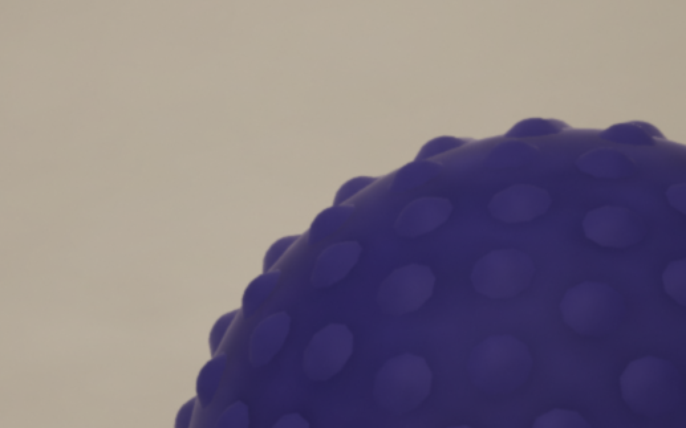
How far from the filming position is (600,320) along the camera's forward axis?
1.375 ft

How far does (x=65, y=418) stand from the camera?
689 millimetres

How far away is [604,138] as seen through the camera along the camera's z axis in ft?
1.46

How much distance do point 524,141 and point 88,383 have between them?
0.26 m

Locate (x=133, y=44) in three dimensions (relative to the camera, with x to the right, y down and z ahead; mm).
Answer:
(-41, -33, 835)

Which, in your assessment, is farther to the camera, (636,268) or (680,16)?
(680,16)

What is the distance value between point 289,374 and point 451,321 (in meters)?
0.02

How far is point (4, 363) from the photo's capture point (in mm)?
709

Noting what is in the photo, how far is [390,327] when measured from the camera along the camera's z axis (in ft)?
1.40

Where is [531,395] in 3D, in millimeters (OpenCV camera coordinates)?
(18, 18, 417)

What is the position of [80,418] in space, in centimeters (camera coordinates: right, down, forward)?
(-4.2, 3.3, 68.8)

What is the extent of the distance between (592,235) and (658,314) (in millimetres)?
11

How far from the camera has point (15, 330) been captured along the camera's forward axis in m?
0.72

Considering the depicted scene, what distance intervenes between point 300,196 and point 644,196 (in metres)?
0.33

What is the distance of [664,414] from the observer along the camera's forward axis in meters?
0.42

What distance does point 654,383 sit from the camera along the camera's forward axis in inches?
16.36

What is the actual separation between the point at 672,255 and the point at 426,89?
37.9 centimetres

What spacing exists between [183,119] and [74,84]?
0.099ft

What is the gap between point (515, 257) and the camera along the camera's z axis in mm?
424
